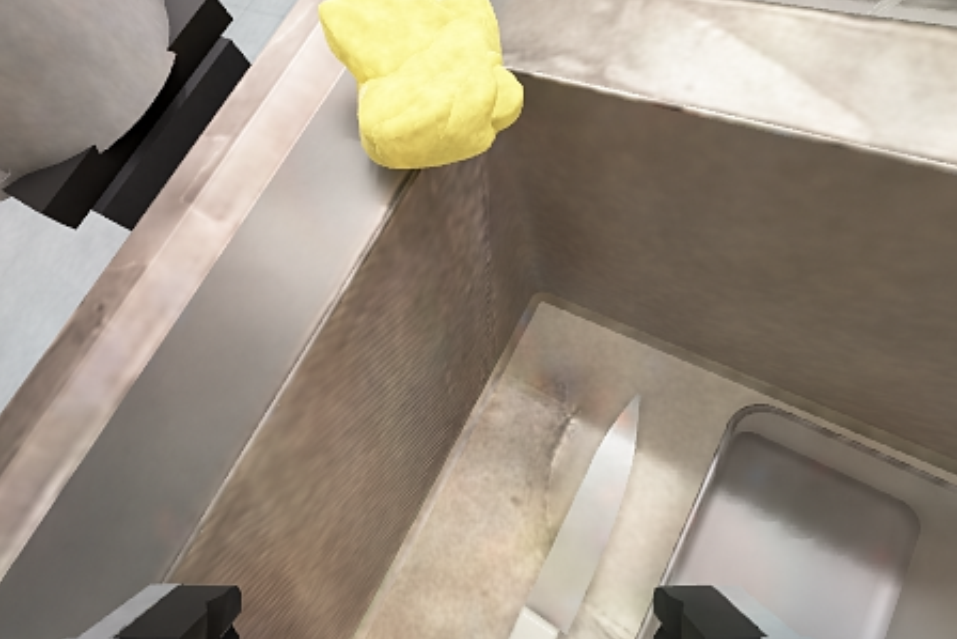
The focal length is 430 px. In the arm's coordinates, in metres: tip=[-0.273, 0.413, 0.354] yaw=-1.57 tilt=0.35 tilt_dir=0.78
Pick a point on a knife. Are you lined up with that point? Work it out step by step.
Knife: at (590, 503)
Spot straight below the gripper: (553, 493)
Offset right in the picture ≈ 0.035 m
Offset up in the picture ≈ -0.008 m
Picture right, in the arm's axes = (cos(yaw), sin(yaw)) = (cos(-1.57), sin(-1.57)) = (0.001, -1.000)
Picture up, in the arm's axes = (-sin(yaw), cos(yaw)) = (1.000, 0.001)
Move = offset right * picture right + offset up * picture up = 0.035 * (0.001, -1.000) + (-0.008) * (1.000, 0.001) = (-0.008, -0.035) m
New position = tip + move = (-0.273, 0.413) + (-0.008, -0.035) = (-0.281, 0.378) m
Distance to move = sqrt((-0.008)^2 + (-0.035)^2) = 0.036 m
Lined up (within 0.02 m)? 0.036 >= 0.02, so no
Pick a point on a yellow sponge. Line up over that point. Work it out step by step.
Yellow sponge: at (411, 78)
Spot straight below the gripper: (553, 493)
Offset right in the picture ≈ -0.033 m
Offset up in the picture ≈ 0.181 m
Picture right, in the arm's axes = (cos(yaw), sin(yaw)) = (cos(-1.57), sin(-1.57)) = (0.001, -1.000)
Picture up, in the arm's axes = (-sin(yaw), cos(yaw)) = (1.000, 0.001)
Move = offset right * picture right + offset up * picture up = -0.033 * (0.001, -1.000) + 0.181 * (1.000, 0.001) = (0.181, 0.033) m
New position = tip + move = (-0.273, 0.413) + (0.181, 0.033) = (-0.092, 0.446) m
Distance to move = sqrt(0.181^2 + 0.033^2) = 0.184 m
Lined up to begin with (within 0.02 m)? 0.184 >= 0.02, so no
